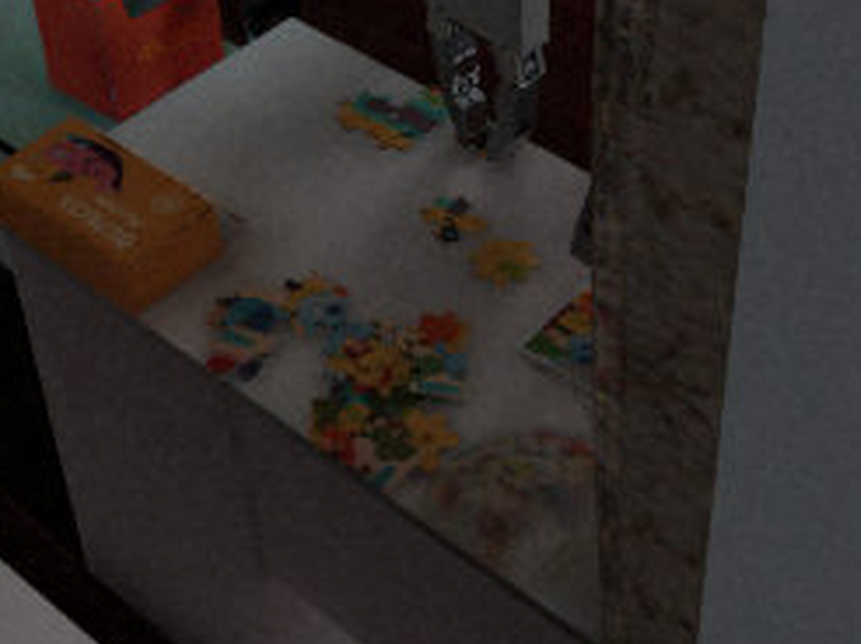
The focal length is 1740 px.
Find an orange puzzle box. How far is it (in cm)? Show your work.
Position in the image: (110, 243)
Endpoints: (63, 269), (141, 157)
Size in the image = √((141 - 63)² + (269 - 157)²) = 136 px
Real size ≈ 13.8 cm
Depth = focal length · real size / size in the image = 1740 · 13.8 / 136 = 176.6 cm
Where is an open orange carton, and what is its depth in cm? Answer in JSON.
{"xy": [120, 47], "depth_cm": 231.8}
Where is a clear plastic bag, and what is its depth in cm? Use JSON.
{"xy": [540, 505], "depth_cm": 147.6}
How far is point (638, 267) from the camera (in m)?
1.122
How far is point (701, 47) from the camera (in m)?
0.984
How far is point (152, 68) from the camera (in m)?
2.381
